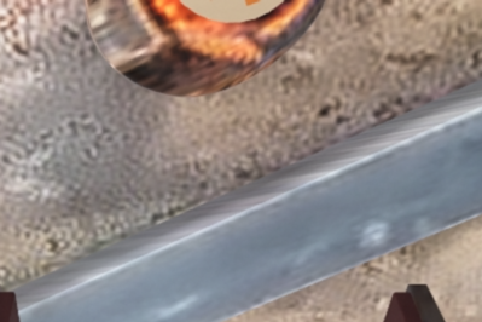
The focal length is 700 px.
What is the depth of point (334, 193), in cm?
22.8
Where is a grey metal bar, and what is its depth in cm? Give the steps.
Pixel: (271, 257)
Opposite edges: (252, 181), (300, 289)
Size in the image = √((300 − 252)² + (289 − 181)²) = 118 px
Actual size ≈ 4.1 cm
Distance from the camera = focal length × actual size ÷ size in the image = 700 × 4.1 ÷ 118 = 24.3 cm
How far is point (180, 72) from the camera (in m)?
0.203
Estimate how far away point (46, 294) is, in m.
0.248
